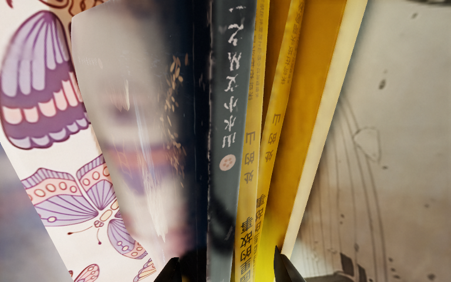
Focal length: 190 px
Along where the gripper points, the separation between its tips and the point at [97, 56] is 4.5 cm.
The Euclidean distance from the gripper fingertips to the point at [156, 171] is 5.5 cm.
With respect to the gripper tips, the lateral displacement of the point at [97, 56] is 6.7 cm left.
